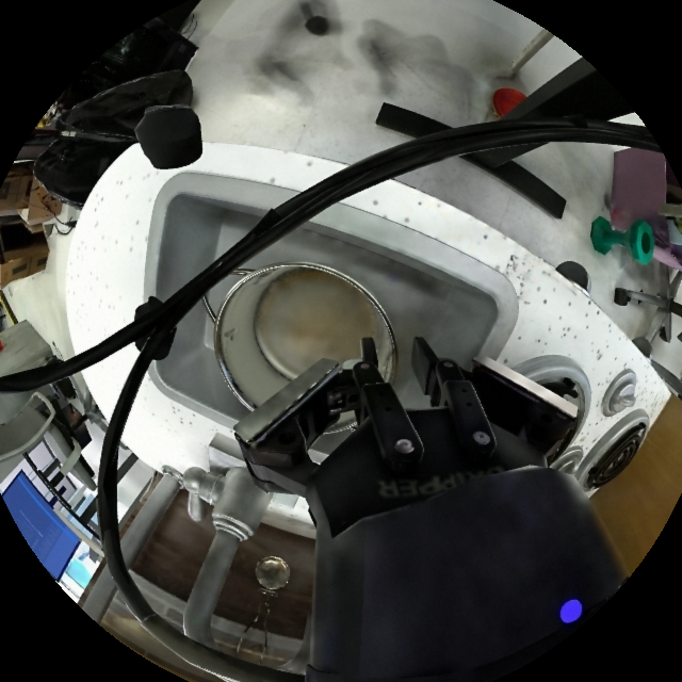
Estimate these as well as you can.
Which has more distance from the camera: the office chair at (623, 293) or the point at (174, 487)?
Answer:
office chair at (623, 293)
Which has more distance from the camera: the faucet handle at (194, 485) or the tap spout at (214, 558)?
Answer:
faucet handle
Which has more distance from the camera: the hanging metal disc at (273, 577) or the point at (500, 159)?
Answer:
point at (500, 159)
